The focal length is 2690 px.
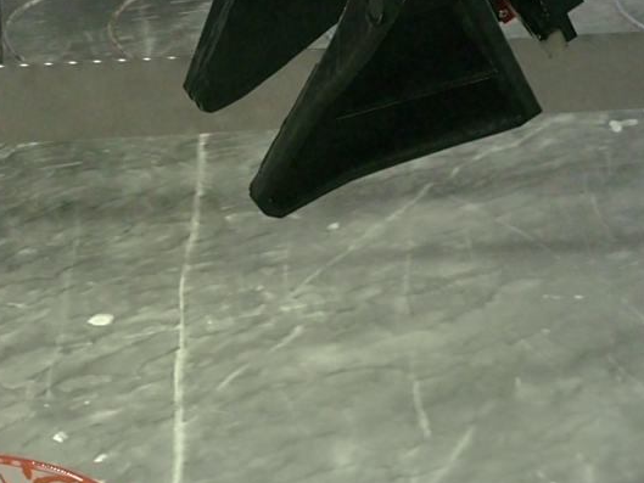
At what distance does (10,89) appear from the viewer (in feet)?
2.94

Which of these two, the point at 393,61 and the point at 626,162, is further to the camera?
the point at 626,162

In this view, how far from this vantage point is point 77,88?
89.8 centimetres

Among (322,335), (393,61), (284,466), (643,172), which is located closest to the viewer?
(393,61)

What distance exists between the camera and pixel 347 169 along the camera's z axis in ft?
2.39

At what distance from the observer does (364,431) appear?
843 mm

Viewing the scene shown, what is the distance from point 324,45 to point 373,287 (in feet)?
0.61

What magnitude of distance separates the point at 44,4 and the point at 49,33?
28mm

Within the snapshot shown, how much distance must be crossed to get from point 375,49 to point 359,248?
261 mm

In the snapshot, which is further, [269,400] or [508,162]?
[508,162]

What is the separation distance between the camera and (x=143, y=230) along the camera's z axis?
0.95m

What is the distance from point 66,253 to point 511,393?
174 mm

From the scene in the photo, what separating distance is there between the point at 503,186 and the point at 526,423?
152 mm

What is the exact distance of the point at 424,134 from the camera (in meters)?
0.72

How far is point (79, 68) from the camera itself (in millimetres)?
894

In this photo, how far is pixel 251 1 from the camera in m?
0.73

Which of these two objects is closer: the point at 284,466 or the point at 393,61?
the point at 393,61

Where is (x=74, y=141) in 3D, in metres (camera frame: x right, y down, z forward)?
(-0.093, -0.037, 1.008)

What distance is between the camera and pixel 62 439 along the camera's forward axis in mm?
840

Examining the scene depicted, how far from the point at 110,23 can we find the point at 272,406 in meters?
0.19

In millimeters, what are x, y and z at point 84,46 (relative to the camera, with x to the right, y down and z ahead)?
(-95, -78, 1077)

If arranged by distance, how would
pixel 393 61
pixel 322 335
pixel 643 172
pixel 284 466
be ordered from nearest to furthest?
pixel 393 61 < pixel 284 466 < pixel 322 335 < pixel 643 172

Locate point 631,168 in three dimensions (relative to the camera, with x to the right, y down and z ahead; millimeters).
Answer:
(114, -27, 987)
